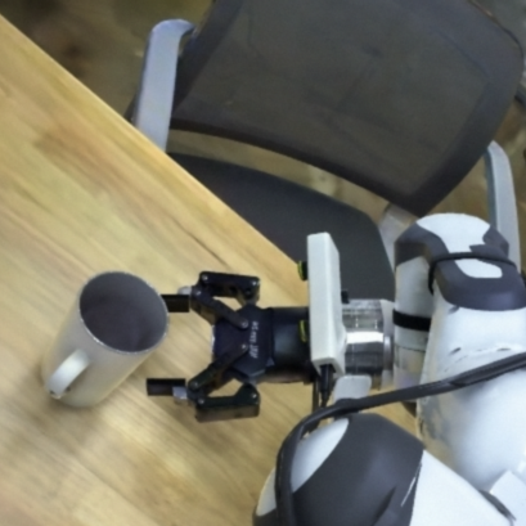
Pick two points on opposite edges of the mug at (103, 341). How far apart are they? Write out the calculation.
Physical span ~ 8.0 cm
Opposite edges: (63, 319), (142, 362)
Apparent span = sqrt((142 - 63)**2 + (362 - 319)**2) = 90 px
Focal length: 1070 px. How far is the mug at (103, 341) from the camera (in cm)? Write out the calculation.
Distance = focal length * physical span / apparent span = 1070 * 8.0 / 90 = 95.1 cm
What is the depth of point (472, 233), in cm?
88.0
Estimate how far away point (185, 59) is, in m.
1.37
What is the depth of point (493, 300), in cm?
72.6
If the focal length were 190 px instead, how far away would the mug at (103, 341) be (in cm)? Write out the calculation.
Distance = focal length * physical span / apparent span = 190 * 8.0 / 90 = 16.9 cm
